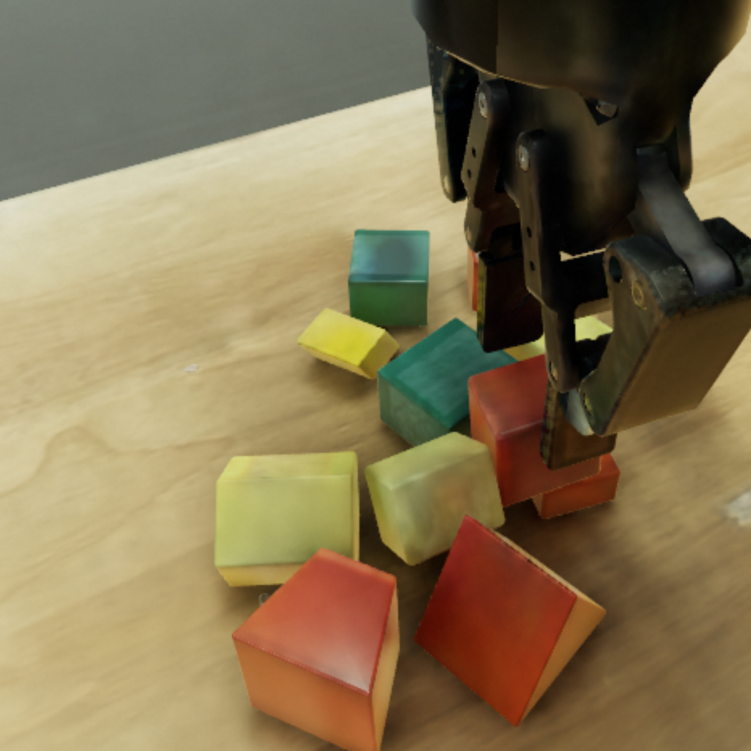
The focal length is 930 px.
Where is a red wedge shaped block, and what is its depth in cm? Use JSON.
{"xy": [537, 614], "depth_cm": 25.7}
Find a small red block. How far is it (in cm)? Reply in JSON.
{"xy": [582, 498], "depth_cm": 31.4}
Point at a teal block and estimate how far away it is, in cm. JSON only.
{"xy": [402, 261], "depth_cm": 37.7}
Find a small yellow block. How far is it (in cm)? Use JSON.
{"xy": [356, 348], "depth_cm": 34.8}
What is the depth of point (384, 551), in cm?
30.4
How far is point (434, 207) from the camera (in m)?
0.449
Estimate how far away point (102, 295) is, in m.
0.392
